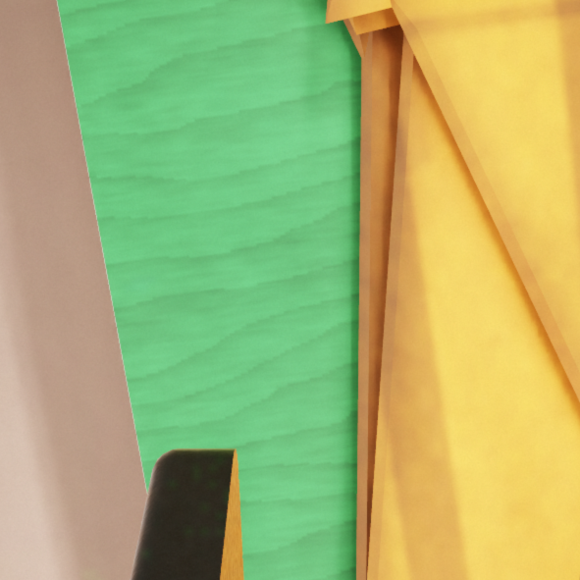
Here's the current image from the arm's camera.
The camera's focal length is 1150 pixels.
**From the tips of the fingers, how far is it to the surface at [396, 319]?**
4.8 centimeters

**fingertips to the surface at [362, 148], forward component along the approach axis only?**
6.2 centimeters

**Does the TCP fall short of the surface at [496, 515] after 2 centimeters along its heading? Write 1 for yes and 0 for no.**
1

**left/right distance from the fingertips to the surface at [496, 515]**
Right 1.4 centimeters

